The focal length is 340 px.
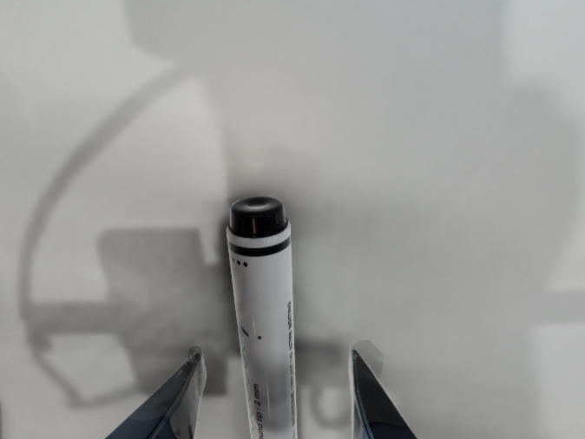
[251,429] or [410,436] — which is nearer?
[410,436]

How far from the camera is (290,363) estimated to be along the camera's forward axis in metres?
0.09

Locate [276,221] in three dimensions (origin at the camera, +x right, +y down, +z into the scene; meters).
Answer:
(-0.004, 0.001, 0.077)

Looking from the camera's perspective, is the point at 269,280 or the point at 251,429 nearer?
the point at 269,280

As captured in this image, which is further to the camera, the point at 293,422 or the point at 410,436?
the point at 293,422

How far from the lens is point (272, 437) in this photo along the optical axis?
101mm

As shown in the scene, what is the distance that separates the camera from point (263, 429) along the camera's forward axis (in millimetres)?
100

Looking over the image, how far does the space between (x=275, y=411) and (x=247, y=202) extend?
6.1 cm

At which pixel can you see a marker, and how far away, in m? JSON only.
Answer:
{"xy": [264, 363], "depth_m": 0.089}

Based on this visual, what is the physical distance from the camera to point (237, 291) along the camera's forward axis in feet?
0.27

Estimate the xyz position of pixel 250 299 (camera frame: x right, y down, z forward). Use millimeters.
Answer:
(-10, 20, 82)

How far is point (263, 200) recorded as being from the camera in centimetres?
8.2

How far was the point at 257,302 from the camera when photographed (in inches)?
3.22

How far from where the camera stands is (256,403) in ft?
0.32

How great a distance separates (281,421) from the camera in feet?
0.33
